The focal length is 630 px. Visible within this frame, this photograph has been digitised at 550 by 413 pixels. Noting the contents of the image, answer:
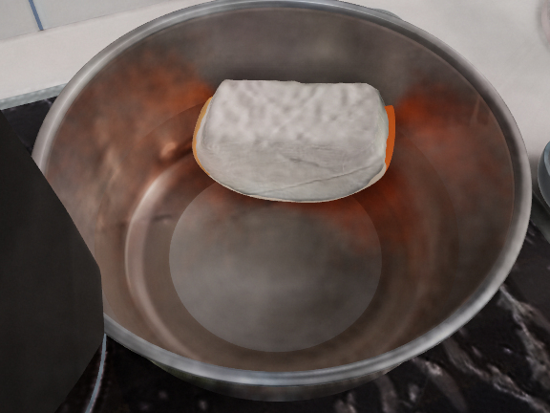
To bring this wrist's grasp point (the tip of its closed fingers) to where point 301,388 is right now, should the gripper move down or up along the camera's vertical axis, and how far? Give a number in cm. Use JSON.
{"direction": "down", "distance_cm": 2.4}

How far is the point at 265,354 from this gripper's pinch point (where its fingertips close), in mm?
81

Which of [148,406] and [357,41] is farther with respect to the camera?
[357,41]

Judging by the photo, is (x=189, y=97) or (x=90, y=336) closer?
(x=90, y=336)

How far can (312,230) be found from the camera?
19.8 cm

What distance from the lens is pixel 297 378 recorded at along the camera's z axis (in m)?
0.121

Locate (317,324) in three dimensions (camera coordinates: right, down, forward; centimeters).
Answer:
(1.2, 3.4, 18.1)

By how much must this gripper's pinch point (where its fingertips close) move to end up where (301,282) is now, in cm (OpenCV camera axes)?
(-0.1, 0.8, 8.8)

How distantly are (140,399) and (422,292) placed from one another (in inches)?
3.32

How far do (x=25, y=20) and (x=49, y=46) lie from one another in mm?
14

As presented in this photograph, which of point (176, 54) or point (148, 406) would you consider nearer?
point (148, 406)

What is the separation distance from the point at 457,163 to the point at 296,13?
0.065 metres

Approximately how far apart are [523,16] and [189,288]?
18.6cm

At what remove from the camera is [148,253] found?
19.2 cm

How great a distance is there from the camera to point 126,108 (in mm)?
186

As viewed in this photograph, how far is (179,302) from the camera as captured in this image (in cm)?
18.4

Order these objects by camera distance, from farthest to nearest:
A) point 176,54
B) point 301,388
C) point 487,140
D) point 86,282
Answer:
point 176,54 → point 487,140 → point 301,388 → point 86,282

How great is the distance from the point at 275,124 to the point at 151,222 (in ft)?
0.167

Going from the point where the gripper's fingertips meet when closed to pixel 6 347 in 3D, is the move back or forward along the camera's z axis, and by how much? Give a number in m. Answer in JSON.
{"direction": "back", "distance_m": 0.034}

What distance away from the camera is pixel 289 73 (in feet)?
0.671

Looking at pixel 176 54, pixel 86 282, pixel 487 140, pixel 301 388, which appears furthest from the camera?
pixel 176 54

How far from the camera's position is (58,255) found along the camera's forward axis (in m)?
0.079

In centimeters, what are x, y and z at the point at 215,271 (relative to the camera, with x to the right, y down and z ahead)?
(-1.8, 2.0, 19.0)

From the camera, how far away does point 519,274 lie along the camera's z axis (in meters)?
0.193

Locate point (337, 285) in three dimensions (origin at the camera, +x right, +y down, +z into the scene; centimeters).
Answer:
(1.9, 2.3, 18.8)

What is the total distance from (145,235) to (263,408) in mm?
64

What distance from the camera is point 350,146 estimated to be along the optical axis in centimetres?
17.5
